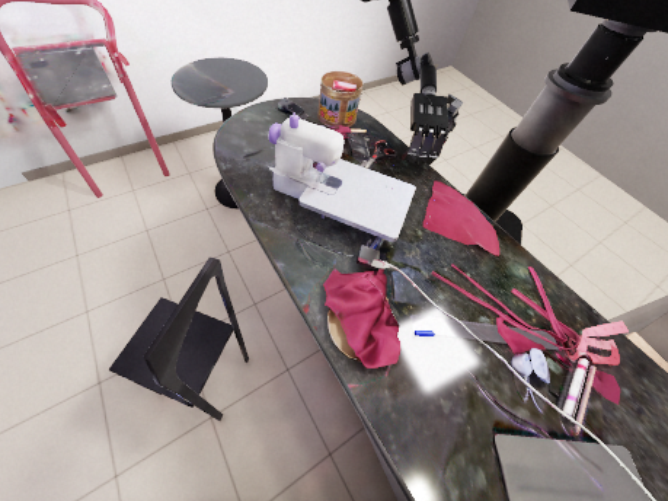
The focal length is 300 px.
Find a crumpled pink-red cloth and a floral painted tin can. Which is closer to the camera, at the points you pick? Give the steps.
Crumpled pink-red cloth: pixel (374, 348), depth ≈ 61.0 cm
Floral painted tin can: pixel (342, 108), depth ≈ 102.6 cm
Depths: 61.0 < 102.6
Closer: crumpled pink-red cloth
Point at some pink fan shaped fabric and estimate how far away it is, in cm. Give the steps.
Location: (476, 229)
Edges: (428, 203), (496, 231)
Span in pixels = √((496 − 428)² + (231 − 203)²) = 74 px
Real span ≈ 20.1 cm
Depth = focal length × real span ÷ span in pixels = 300 × 20.1 ÷ 74 = 81.5 cm
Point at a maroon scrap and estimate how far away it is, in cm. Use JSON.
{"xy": [603, 382], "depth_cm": 62.8}
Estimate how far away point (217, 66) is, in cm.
146.2
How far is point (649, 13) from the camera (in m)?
0.634
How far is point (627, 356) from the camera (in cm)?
66.9
